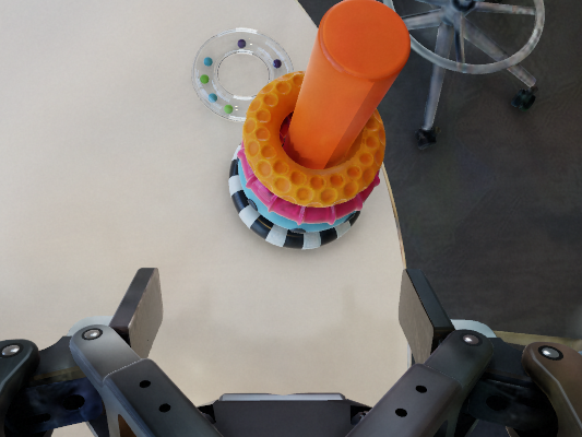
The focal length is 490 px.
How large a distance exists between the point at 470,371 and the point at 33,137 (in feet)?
1.189

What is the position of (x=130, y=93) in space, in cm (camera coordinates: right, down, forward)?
(-12.9, -10.1, 39.3)

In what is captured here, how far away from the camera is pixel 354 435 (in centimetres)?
9.8

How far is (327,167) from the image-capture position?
11.82 inches

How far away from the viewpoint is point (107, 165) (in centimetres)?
37.5

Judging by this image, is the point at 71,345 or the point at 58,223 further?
the point at 58,223

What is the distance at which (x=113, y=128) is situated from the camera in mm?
383

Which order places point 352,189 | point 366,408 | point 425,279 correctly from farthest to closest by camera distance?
point 352,189, point 425,279, point 366,408

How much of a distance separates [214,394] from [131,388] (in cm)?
25.2

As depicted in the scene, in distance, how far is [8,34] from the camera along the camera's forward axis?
392 mm

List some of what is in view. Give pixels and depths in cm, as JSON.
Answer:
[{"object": "high chair", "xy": [455, 14], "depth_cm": 147.4}, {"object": "orange ring toss post", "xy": [379, 39], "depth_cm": 20.6}, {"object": "clear ring", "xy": [270, 57], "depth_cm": 39.8}]

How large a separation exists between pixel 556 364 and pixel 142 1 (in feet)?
1.362

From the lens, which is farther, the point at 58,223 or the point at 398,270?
the point at 398,270

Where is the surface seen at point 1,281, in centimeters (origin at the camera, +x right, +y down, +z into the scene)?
(-20.4, 4.4, 34.2)

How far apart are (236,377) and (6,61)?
30.5 centimetres

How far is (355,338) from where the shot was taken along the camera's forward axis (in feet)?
1.205

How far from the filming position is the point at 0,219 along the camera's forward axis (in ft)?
1.158

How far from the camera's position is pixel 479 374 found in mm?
124
